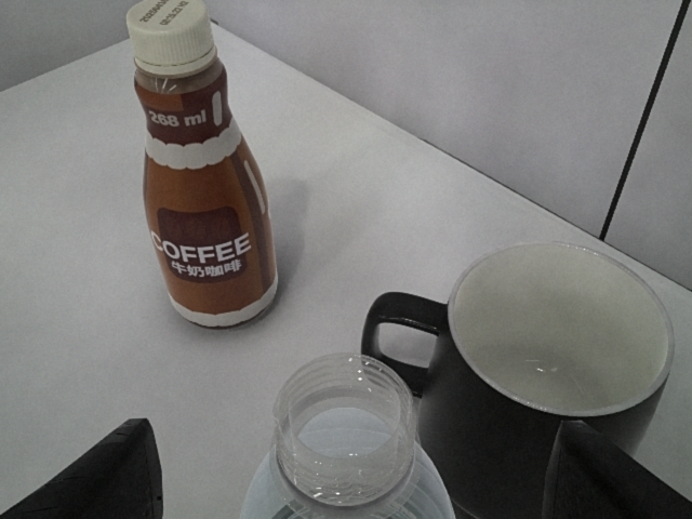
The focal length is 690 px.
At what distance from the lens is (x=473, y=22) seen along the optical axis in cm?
39.4

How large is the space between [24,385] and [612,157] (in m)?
0.328

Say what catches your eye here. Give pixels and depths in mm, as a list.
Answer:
- brown coffee bottle [211,229]: 308 mm

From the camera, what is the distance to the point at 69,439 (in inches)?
12.67

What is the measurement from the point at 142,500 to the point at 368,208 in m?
0.331

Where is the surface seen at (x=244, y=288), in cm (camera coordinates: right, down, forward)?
(-5.0, 1.4, 34.1)

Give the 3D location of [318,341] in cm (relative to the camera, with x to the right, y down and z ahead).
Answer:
(-1.4, 4.3, 36.0)

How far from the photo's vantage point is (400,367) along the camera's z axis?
0.313m

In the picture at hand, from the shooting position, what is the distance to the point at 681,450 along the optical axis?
0.315m

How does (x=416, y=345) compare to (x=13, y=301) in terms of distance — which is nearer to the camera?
(x=416, y=345)

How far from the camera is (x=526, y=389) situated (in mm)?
331

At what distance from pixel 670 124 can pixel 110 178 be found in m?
0.335

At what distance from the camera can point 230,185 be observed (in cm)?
30.2

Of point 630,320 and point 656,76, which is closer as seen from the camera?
point 630,320

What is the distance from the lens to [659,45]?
0.322 m

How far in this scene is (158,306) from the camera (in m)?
0.377

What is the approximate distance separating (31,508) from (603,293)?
0.814 feet

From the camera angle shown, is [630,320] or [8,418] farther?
[8,418]
